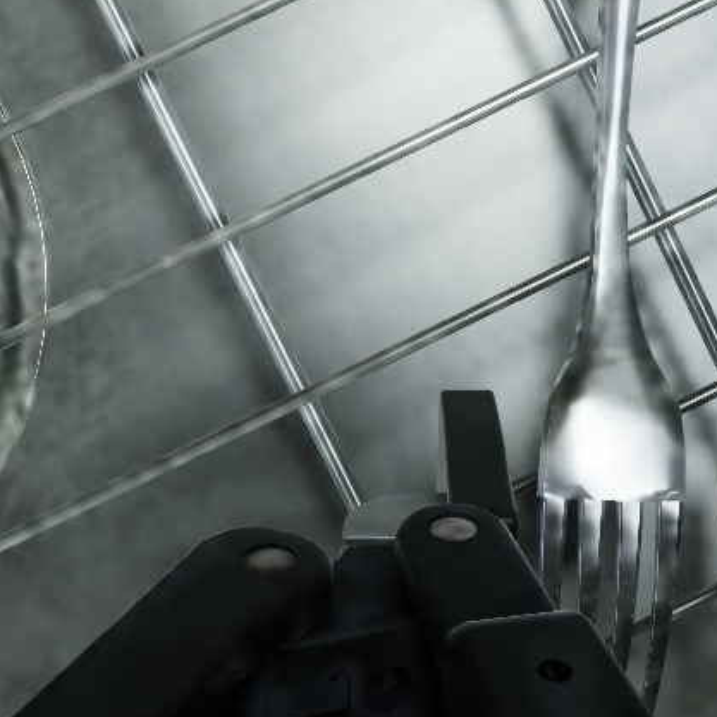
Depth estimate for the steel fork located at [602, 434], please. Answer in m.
0.166 m
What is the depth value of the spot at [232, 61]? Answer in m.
0.202 m
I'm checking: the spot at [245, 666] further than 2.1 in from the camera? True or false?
true
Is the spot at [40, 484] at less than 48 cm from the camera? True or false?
true
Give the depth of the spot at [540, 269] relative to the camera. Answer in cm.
19.9 cm
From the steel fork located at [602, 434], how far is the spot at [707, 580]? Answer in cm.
5.0 cm
